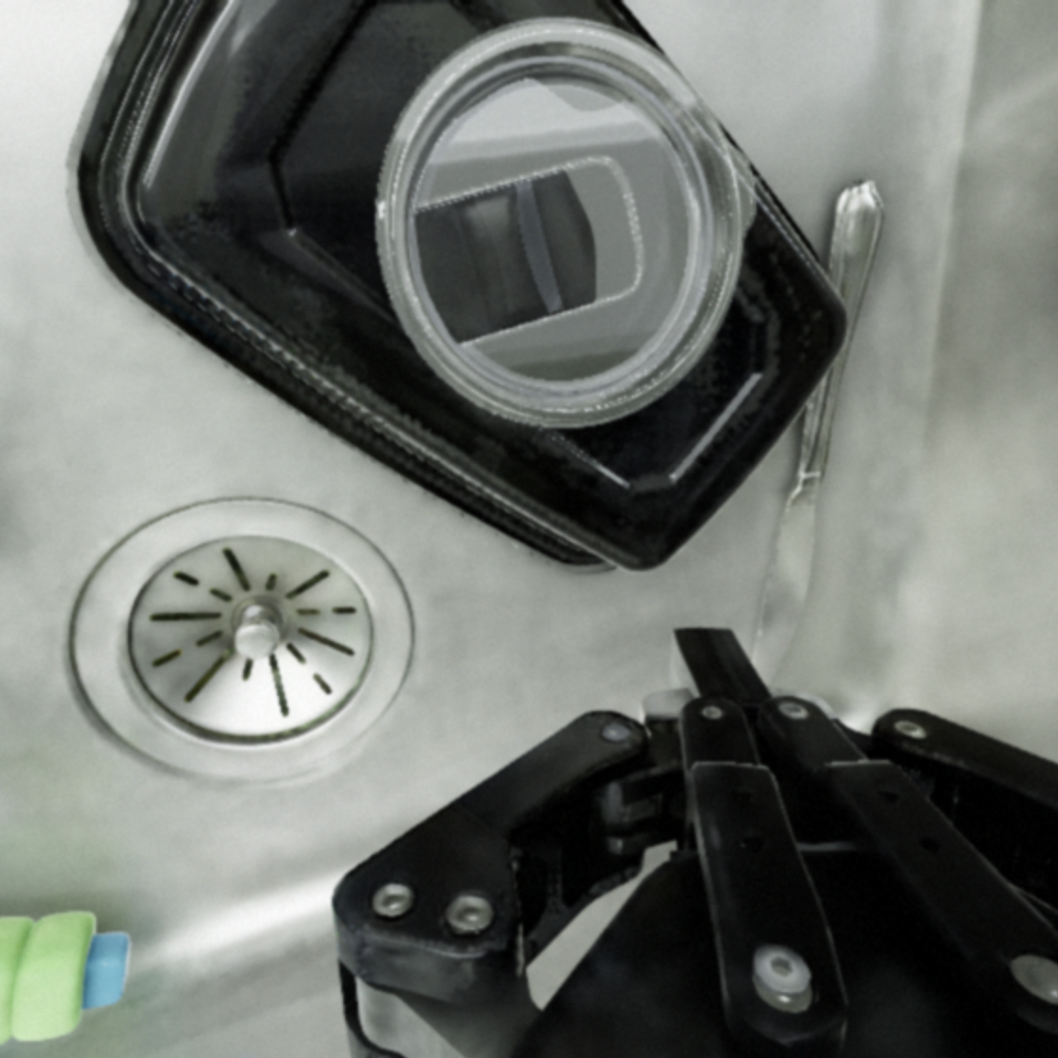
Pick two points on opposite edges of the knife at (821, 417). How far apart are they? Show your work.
Actual size ≈ 20.5 cm
Opposite edges: (775, 670), (866, 179)
Size in pixels = √((866 − 775)² + (670 − 179)²) = 499 px
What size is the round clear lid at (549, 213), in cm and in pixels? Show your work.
Actual size ≈ 8.7 cm
Opposite edges: (421, 85), (697, 361)
Size in pixels = √((697 − 421)² + (361 − 85)²) = 390 px
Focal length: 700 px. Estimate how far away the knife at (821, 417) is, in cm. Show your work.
Distance from the camera = focal length × actual size ÷ size in pixels = 700 × 20.5 ÷ 499 = 28.8 cm
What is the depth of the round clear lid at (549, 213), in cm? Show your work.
Distance from the camera = focal length × actual size ÷ size in pixels = 700 × 8.7 ÷ 390 = 15.6 cm
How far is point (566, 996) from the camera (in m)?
0.075
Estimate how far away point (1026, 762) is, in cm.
11.0
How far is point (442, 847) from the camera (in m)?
0.093
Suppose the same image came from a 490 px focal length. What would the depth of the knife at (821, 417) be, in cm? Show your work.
Distance from the camera = focal length × actual size ÷ size in pixels = 490 × 20.5 ÷ 499 = 20.1 cm
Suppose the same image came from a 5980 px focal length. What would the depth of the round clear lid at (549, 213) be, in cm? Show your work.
Distance from the camera = focal length × actual size ÷ size in pixels = 5980 × 8.7 ÷ 390 = 133.4 cm
